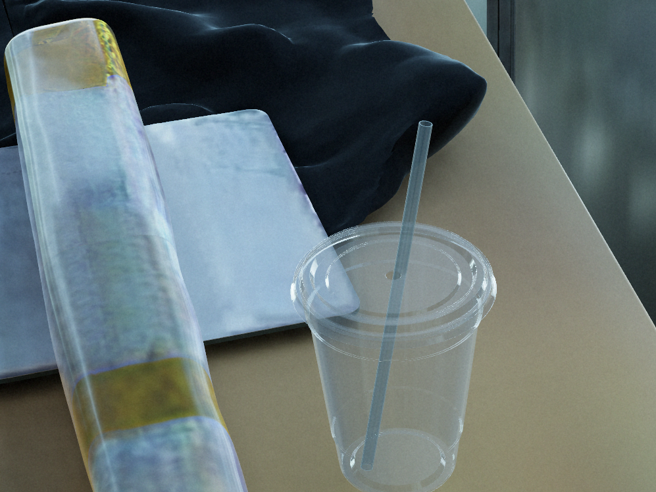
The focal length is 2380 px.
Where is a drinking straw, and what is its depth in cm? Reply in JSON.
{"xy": [407, 218], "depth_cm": 108.1}
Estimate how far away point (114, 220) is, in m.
1.196
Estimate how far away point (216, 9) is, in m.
1.513
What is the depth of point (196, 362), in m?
1.107
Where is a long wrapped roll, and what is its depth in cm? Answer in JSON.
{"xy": [64, 99], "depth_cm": 129.9}
